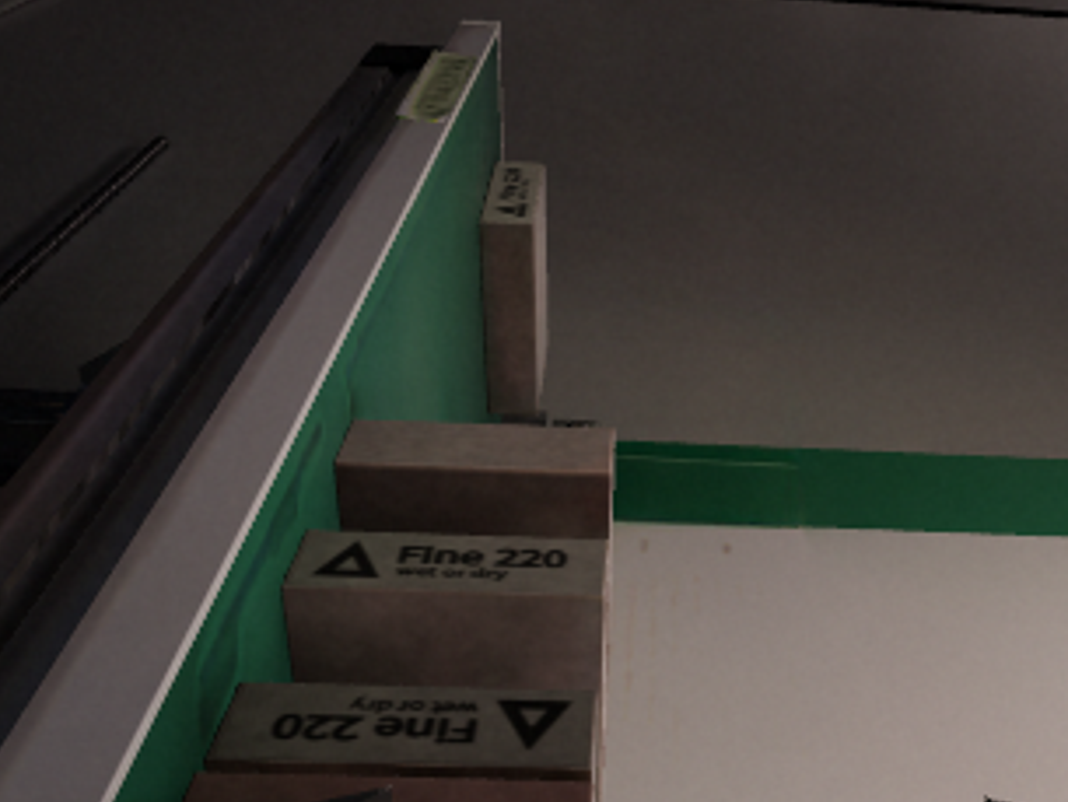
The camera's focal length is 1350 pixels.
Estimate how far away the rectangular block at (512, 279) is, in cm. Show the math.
True span ~ 11.9 cm
Edge pixels: (512, 161), (512, 416)
Span in pixels = 416 - 161 = 255 px
Depth = focal length * true span / span in pixels = 1350 * 11.9 / 255 = 63.0 cm
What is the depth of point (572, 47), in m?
1.86
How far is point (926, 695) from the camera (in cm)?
56.4
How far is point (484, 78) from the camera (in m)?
0.60
